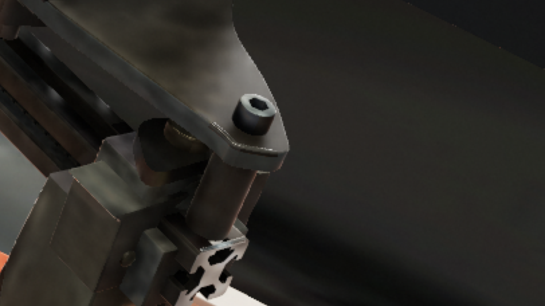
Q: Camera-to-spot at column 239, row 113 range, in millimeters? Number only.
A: 219
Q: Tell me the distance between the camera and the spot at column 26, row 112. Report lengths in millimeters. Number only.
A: 248
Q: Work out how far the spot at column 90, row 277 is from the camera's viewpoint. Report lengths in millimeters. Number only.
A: 228
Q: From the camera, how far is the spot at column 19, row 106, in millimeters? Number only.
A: 249
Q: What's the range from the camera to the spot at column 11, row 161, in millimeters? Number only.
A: 364
